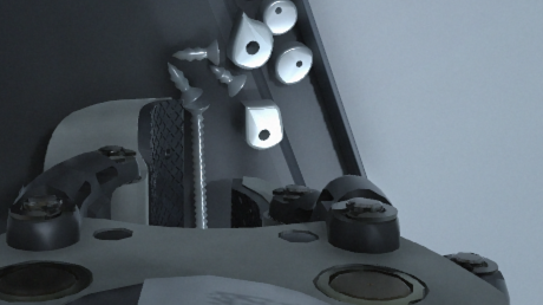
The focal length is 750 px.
Relative to the gripper's current aim, how far over and up or down is the spot at pixel (531, 292) (inches)?
right 4.4 / down 1.9
Right or left: which way to slide the gripper toward the spot at pixel (385, 90)?
right
What's the along-axis gap between the gripper tips and the spot at pixel (531, 292) (inches)?
2.6
